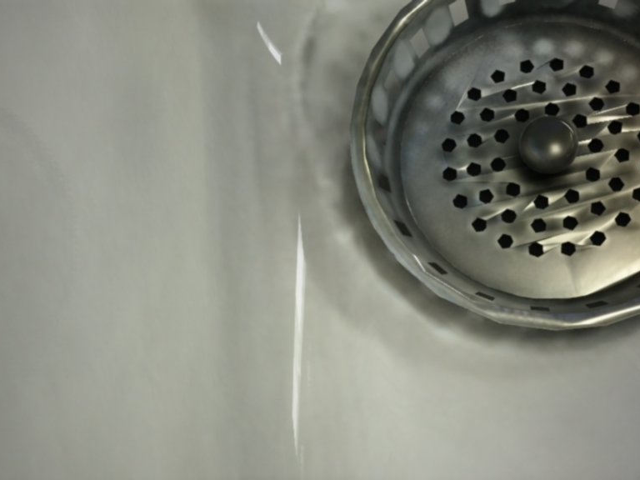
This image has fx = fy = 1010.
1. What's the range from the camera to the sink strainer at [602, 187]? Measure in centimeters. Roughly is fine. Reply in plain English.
About 22 cm.
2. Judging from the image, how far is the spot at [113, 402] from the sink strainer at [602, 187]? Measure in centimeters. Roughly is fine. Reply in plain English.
About 13 cm, straight-line.
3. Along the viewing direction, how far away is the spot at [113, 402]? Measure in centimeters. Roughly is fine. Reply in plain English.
About 14 cm.
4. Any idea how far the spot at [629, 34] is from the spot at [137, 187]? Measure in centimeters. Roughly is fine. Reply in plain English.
I'd say 12 cm.
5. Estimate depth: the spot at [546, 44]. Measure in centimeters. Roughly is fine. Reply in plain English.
Maybe 23 cm.
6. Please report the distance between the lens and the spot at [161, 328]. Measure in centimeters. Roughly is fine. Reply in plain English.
The depth is 17 cm.
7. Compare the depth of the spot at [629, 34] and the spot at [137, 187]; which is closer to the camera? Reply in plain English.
That would be the spot at [137, 187].
